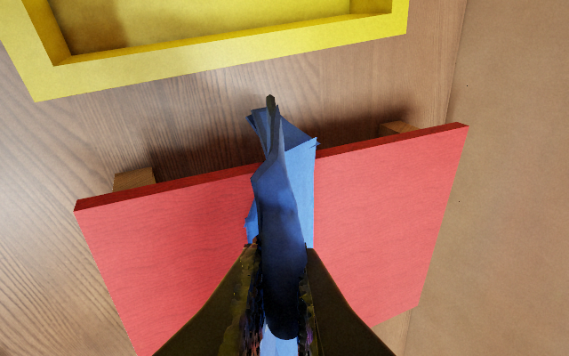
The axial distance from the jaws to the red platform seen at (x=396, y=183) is 26.7 cm.
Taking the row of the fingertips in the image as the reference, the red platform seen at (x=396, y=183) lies above it.
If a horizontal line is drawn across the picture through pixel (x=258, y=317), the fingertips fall above it.
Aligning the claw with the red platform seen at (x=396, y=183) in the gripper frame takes 14.4 cm right and 12.7 cm down.
